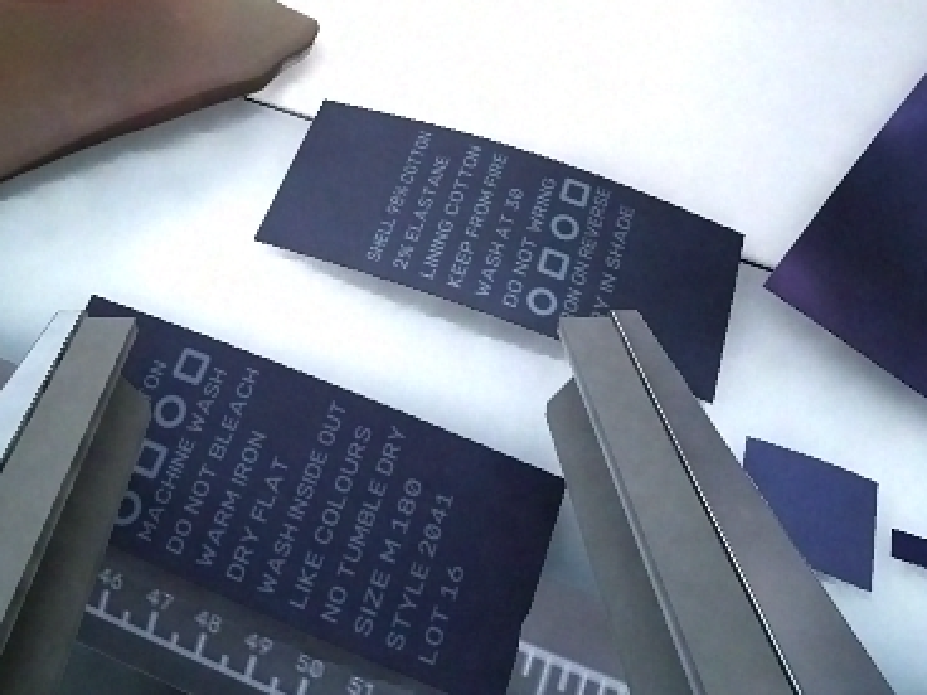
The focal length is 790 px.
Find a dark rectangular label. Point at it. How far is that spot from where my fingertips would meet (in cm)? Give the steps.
Where the fingertips would meet: pixel (348, 338), depth ≈ 13.0 cm
Dark rectangular label: pixel (363, 512), depth ≈ 13.7 cm
Forward = object depth − fingertip depth = 13.7 − 13.0 = 0.7 cm
Right of the fingertips ≈ 0.3 cm
Down from the fingertips ≈ 3.1 cm
Distance = √(forward² + right² + down²) = √(0.7² + 0.3² + 3.1²) = 3.2 cm
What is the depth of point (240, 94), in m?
0.183
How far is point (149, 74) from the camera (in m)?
0.176
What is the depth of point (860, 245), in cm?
16.8
